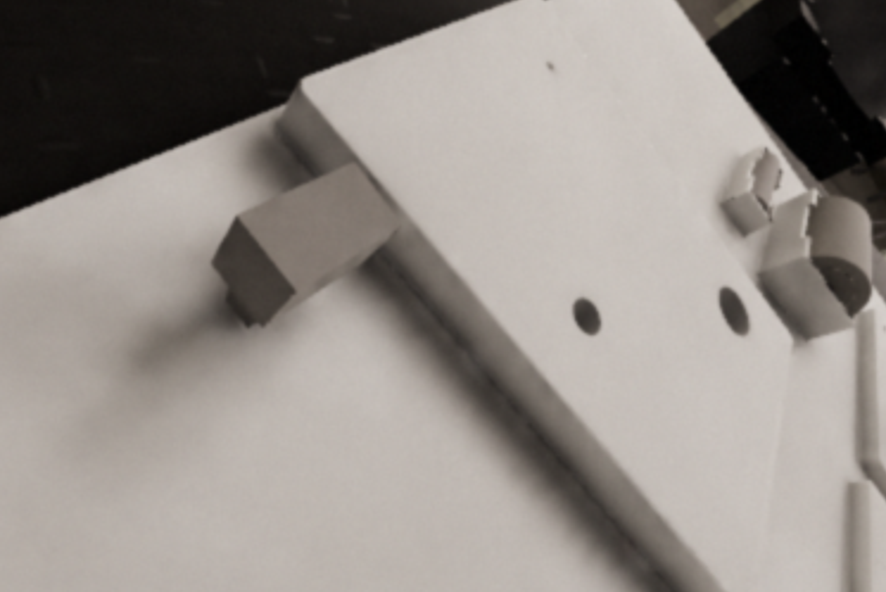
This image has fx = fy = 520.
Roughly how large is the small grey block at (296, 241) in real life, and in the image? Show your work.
Physical size ≈ 2.6 cm
Edge pixels: (228, 285), (375, 190)
Size in the image = √((375 − 228)² + (285 − 190)²) = 175 px
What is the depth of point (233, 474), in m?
0.08
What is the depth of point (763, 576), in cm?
14.7
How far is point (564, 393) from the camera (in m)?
0.11
